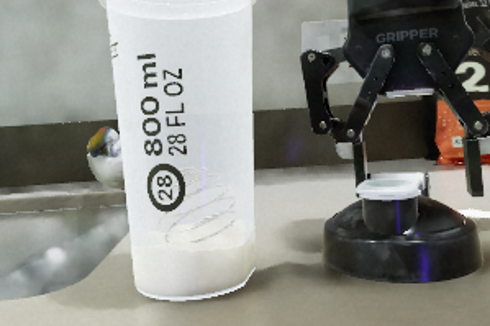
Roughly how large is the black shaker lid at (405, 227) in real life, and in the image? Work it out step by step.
Real size ≈ 8.9 cm
Endpoints: (322, 230), (476, 226)
Size in pixels = √((476 - 322)² + (230 - 226)²) = 154 px
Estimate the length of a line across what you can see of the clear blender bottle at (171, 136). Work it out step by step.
Real size ≈ 7.5 cm
Endpoints: (119, 136), (252, 136)
Size in pixels = 252 - 119 = 133 px
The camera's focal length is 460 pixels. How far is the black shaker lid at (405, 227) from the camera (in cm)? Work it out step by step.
Distance = focal length · real size / size in pixels = 460 · 8.9 / 154 = 26.6 cm
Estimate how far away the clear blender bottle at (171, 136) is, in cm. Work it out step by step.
Distance = focal length · real size / size in pixels = 460 · 7.5 / 133 = 25.9 cm
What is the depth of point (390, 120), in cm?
80.7
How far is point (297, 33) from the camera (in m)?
0.822
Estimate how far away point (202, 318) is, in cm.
21.7
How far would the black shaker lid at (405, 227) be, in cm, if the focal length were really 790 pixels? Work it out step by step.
Distance = focal length · real size / size in pixels = 790 · 8.9 / 154 = 45.7 cm
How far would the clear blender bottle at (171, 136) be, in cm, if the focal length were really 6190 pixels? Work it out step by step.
Distance = focal length · real size / size in pixels = 6190 · 7.5 / 133 = 349.1 cm
